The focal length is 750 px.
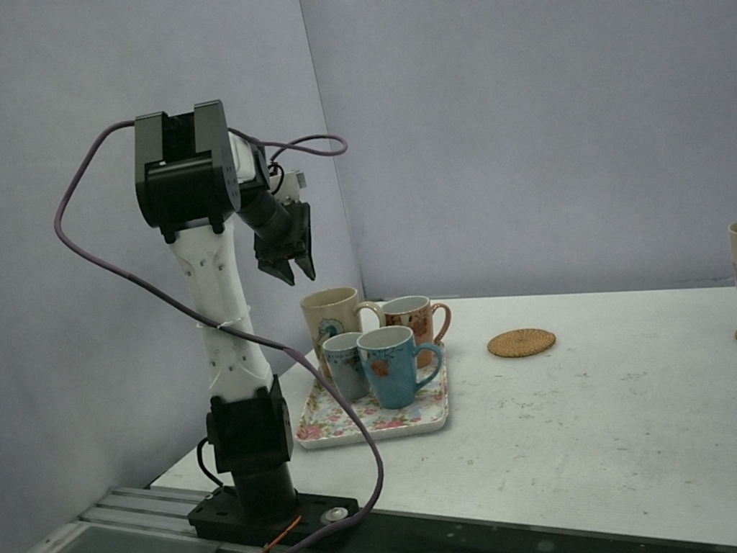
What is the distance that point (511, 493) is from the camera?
2.726 ft

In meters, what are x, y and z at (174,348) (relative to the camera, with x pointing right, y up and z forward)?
(-0.297, -0.111, 1.154)

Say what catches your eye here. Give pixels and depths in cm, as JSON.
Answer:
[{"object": "blue cup", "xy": [386, 364], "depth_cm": 104.5}, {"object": "woven coaster", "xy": [522, 344], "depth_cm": 120.5}]

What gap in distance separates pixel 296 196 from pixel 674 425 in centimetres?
62.3

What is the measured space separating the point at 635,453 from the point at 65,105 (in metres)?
0.838

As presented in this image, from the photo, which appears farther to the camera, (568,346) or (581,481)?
(568,346)

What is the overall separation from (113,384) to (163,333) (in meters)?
0.118

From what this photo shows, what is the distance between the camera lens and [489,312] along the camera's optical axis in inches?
55.09

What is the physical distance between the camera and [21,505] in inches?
35.99

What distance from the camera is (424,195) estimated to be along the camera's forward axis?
1.527 m

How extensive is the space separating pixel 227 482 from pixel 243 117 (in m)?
0.652

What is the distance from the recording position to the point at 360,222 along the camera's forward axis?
5.302 ft

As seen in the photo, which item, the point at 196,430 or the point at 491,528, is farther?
the point at 196,430

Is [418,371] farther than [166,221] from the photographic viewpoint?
Yes

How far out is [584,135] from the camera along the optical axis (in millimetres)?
1346

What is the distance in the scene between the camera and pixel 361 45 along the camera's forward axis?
148.4 centimetres

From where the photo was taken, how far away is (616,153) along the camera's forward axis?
1330mm

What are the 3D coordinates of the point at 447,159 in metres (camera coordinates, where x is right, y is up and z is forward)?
(0.155, 0.230, 1.479)
